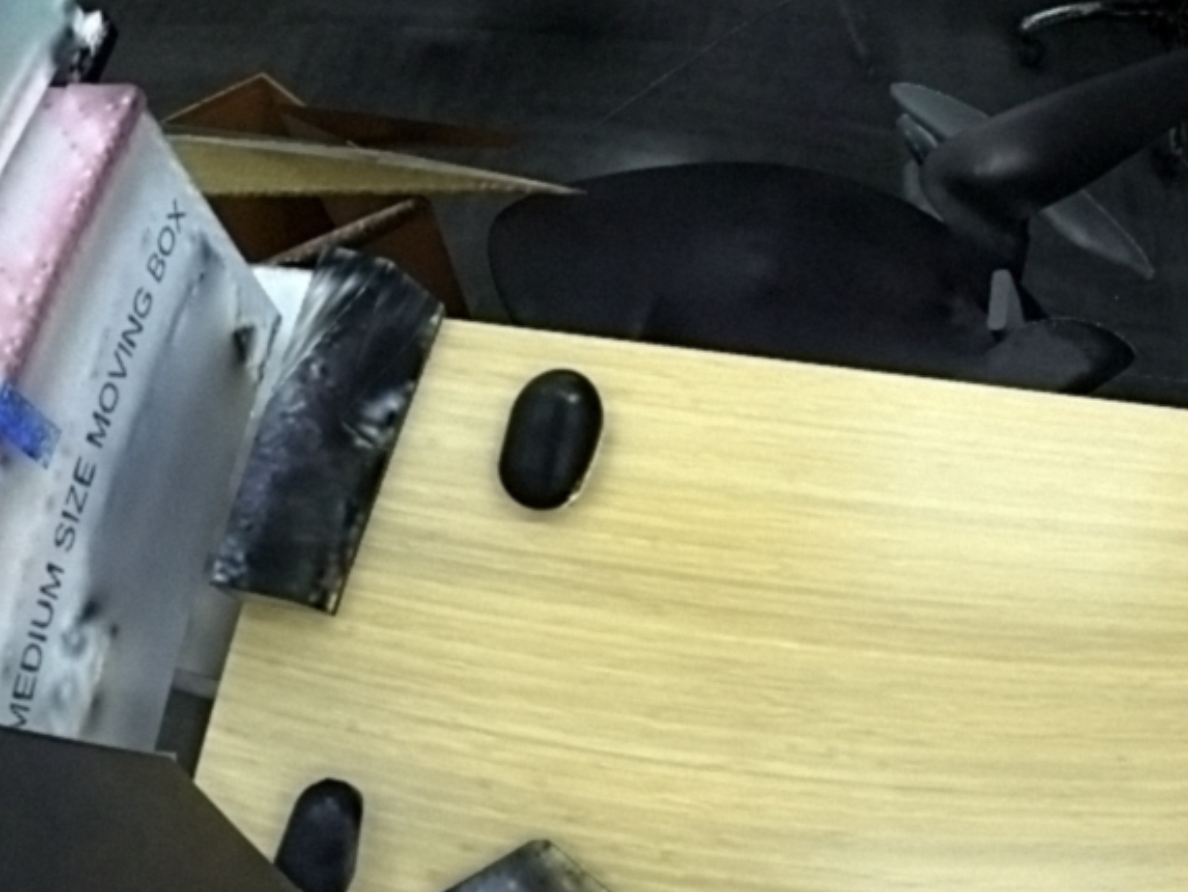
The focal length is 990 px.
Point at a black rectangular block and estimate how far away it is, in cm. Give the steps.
Location: (370, 351)
Edge pixels: (263, 412), (389, 458)
Size in the image = sqrt((389 - 263)**2 + (458 - 412)**2) = 134 px
Actual size ~ 8.7 cm
Distance from the camera = focal length * actual size / size in the image = 990 * 8.7 / 134 = 64.3 cm
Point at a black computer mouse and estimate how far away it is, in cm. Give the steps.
Location: (546, 451)
Edge pixels: (531, 510), (571, 369)
Size in the image = sqrt((571 - 531)**2 + (510 - 369)**2) = 147 px
Actual size ~ 9.3 cm
Distance from the camera = focal length * actual size / size in the image = 990 * 9.3 / 147 = 62.6 cm
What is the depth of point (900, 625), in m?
0.557
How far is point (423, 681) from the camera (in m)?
0.557
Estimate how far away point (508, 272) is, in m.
1.015
